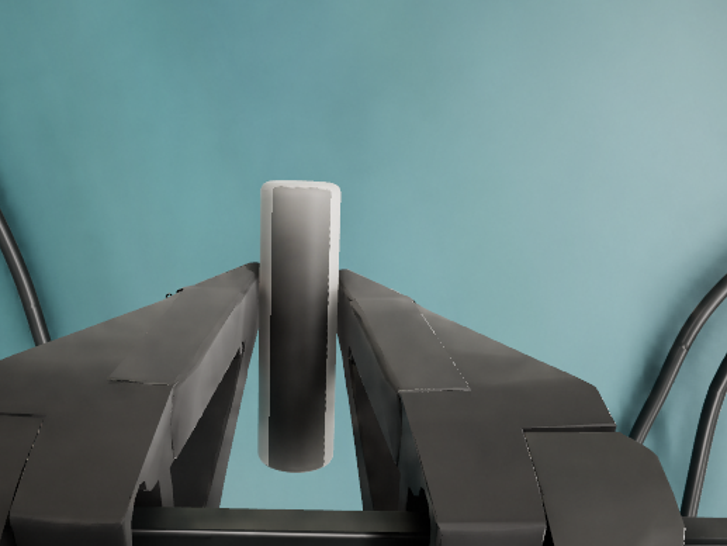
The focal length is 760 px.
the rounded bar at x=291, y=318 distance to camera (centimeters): 15
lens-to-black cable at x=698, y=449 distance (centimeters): 26
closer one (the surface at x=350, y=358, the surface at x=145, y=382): surface at x=145, y=382
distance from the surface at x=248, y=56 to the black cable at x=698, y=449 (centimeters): 20
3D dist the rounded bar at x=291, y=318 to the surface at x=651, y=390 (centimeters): 16
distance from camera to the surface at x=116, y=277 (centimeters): 25
